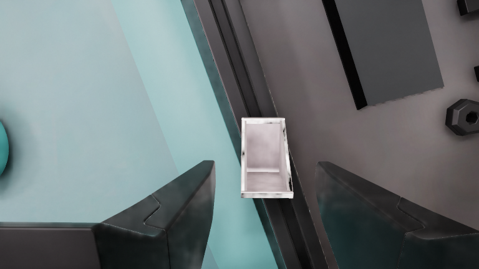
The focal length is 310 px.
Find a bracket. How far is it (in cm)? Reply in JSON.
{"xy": [269, 178], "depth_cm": 12.5}
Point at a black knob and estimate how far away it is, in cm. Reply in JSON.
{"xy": [454, 110], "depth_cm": 15.1}
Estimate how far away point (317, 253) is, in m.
0.14
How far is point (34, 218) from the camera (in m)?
0.16
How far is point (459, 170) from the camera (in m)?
0.16
